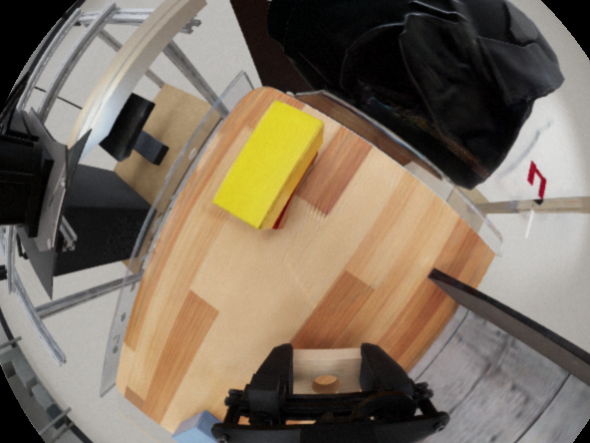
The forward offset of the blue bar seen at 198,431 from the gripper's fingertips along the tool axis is 1 centimeter.
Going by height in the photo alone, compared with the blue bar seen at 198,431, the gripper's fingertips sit higher.
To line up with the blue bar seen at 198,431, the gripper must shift left.
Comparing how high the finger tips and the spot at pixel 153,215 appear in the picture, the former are lower.
